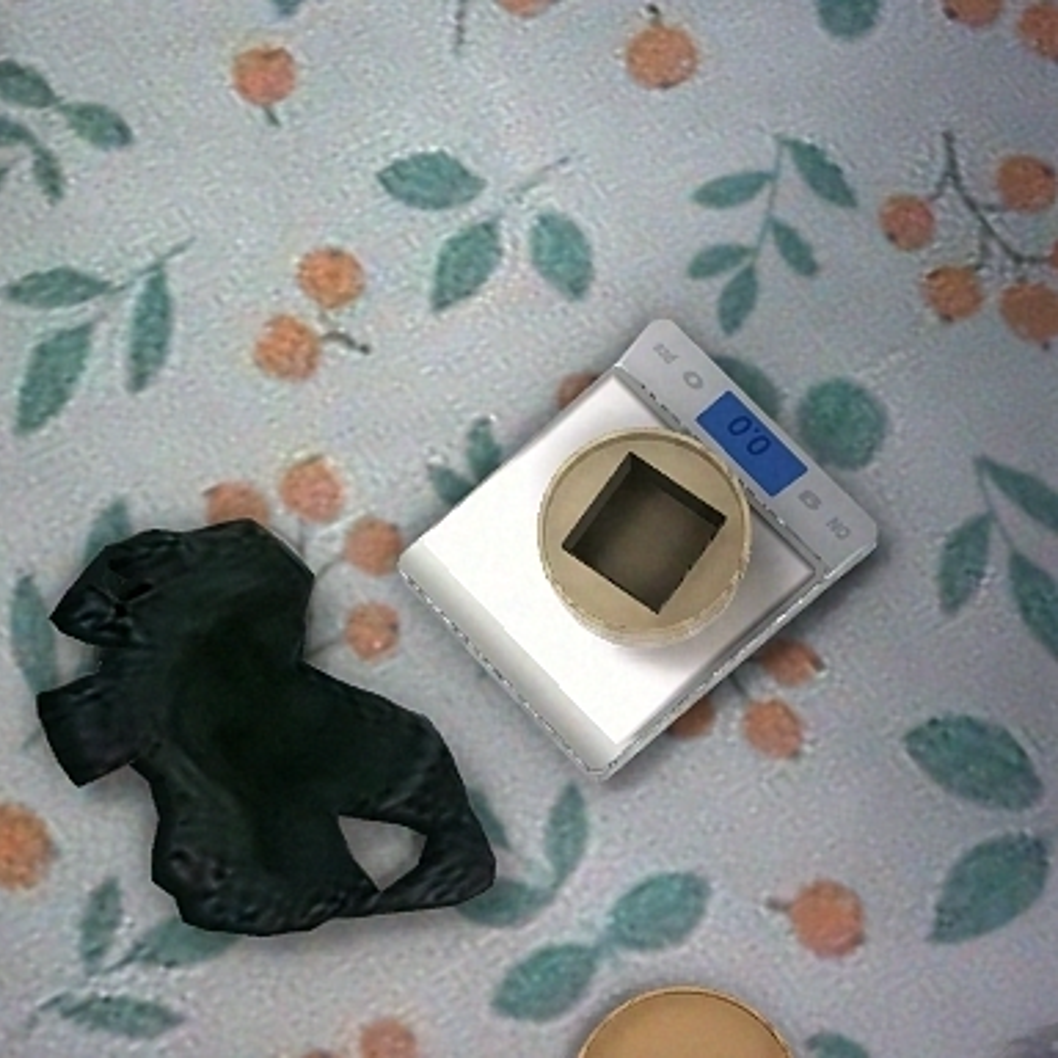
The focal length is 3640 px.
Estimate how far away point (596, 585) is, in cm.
115.9
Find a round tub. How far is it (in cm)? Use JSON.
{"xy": [635, 524], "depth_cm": 118.0}
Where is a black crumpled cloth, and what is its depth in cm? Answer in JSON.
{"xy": [232, 770], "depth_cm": 117.7}
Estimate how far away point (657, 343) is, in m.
1.206
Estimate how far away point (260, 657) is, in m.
1.185
